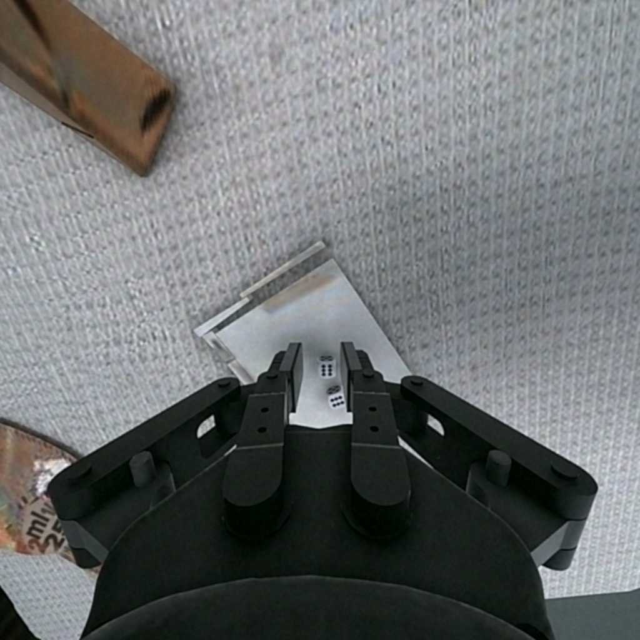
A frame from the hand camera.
Work out how far the surface at 127,381 is from the camera's viewpoint. [centimeters] Approx. 20 centimetres
Work out how far the surface at 620,372 is from the camera's viewpoint. [centimeters] Approx. 19 centimetres
Work out how far the brown cardboard box at 107,114 is from the camera's viewpoint. [centimeters] Approx. 11 centimetres
Work out how far the surface at 523,363 is from the camera's viewpoint. [centimeters] Approx. 19 centimetres
Work out how far the surface at 59,357 is from the camera's viewpoint. [centimeters] Approx. 19 centimetres
Work out how far the surface at 514,22 is from the camera's viewpoint. [centimeters] Approx. 14 centimetres
